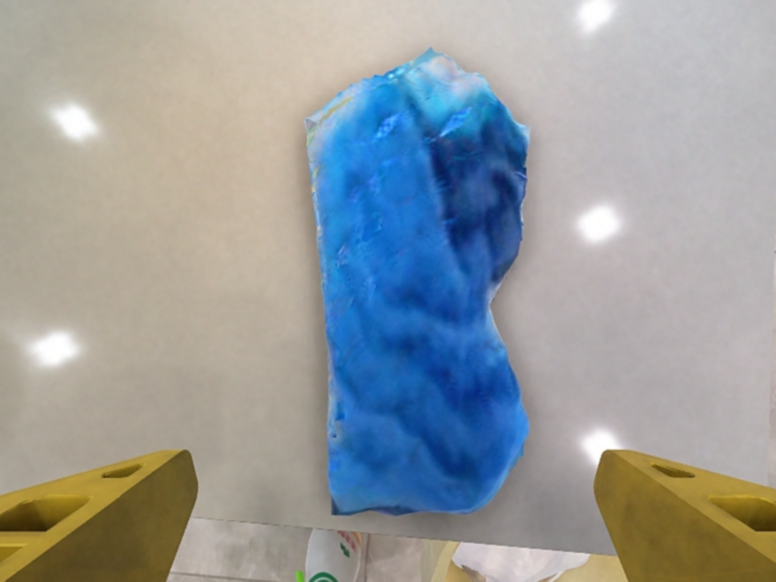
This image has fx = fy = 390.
how far should the hand go to the side and up or down to be in front of point (448, 226)
Measure in cm.
right 1.9 / up 4.2
How far forward along the gripper's pointing direction does point (351, 235) sit relative to the gripper's fingertips in cm? Digits only.
7.4
how far left or right do the fingers have to go to be in line with point (351, 235)
Measure in cm.
left 1.6
Does point (342, 377) appear on the left or right relative to the tool tip?
left
